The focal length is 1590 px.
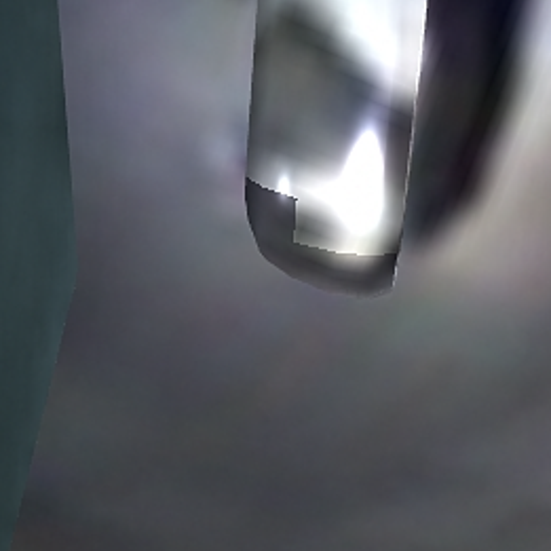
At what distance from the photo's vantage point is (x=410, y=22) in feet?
0.346

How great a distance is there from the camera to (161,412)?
0.423ft

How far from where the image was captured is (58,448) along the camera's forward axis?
13.6 centimetres

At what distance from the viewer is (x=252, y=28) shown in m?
0.109

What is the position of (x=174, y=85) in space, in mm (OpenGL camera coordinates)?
(-7, 13, -111)

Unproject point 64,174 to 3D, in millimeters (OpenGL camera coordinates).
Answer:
(-10, 5, -74)

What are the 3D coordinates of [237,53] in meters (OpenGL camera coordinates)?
(-0.003, 0.015, -0.110)

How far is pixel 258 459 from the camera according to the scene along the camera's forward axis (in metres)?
0.132

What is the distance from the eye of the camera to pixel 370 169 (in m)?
0.109

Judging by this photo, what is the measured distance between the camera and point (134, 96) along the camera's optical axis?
11.2 centimetres

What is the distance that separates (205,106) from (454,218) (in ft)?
0.065

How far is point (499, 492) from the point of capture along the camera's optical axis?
0.136 m

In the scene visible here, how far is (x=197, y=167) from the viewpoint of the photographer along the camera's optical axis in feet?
0.374
